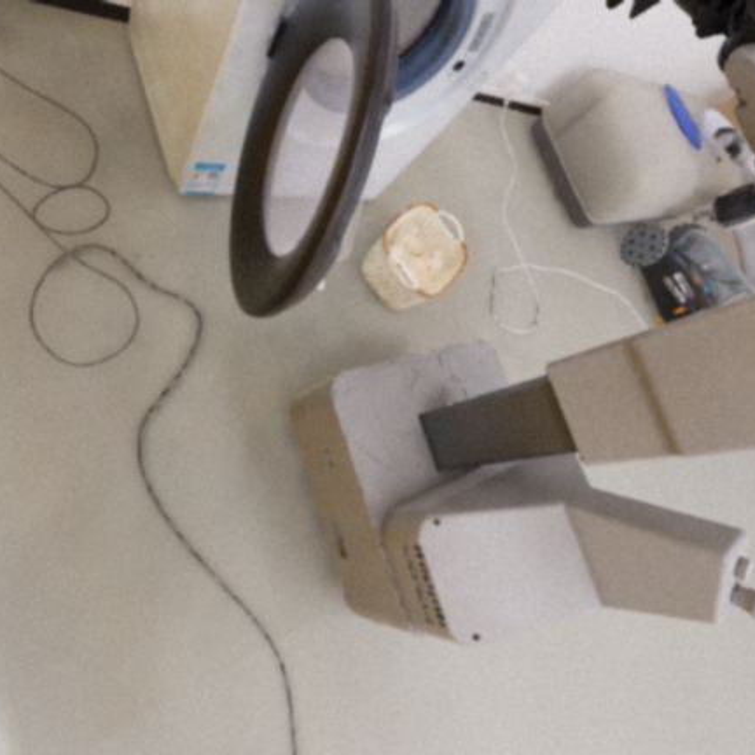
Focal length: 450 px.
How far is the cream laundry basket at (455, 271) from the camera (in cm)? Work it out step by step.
Physical size ≈ 32.3 cm
Edge pixels: (379, 295), (455, 218)
Apparent size = √((455 − 379)² + (295 − 218)²) = 108 px
Depth = focal length × physical size ÷ apparent size = 450 × 32.3 ÷ 108 = 134.6 cm
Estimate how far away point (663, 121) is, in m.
1.864
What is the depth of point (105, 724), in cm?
73.5
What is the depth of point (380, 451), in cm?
84.5
